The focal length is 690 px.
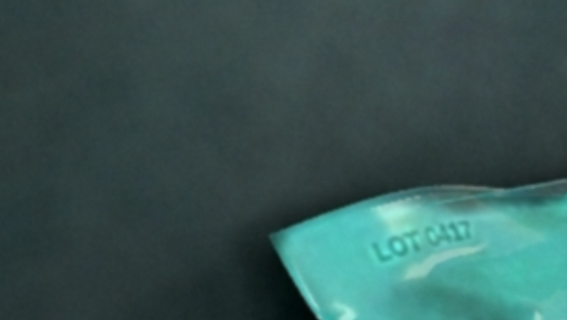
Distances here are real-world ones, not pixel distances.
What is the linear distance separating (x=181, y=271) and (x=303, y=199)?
0.033 m

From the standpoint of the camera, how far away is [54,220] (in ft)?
0.454

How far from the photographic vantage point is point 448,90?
0.178 meters

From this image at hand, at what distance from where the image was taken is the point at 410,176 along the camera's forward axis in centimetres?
17.3

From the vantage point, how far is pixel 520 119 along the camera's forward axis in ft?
0.616

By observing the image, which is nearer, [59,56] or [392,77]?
[59,56]

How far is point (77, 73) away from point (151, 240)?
0.038 meters

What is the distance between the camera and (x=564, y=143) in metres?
0.194

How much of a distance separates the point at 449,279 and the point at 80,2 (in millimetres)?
96

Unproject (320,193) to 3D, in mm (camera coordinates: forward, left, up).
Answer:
(163, -9, -8)

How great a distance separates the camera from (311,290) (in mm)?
138

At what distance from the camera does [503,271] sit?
15.4 centimetres

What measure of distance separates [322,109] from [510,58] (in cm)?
5.9

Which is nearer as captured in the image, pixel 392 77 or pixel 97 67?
pixel 97 67

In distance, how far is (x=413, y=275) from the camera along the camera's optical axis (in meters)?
0.147

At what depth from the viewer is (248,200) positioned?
0.510 feet

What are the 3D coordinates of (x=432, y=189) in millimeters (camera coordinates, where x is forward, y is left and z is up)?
(156, -33, -7)

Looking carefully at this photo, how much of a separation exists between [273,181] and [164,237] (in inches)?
1.09

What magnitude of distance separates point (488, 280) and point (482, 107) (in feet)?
0.174

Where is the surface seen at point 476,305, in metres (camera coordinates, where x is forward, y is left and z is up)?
(0.146, -0.040, -0.030)
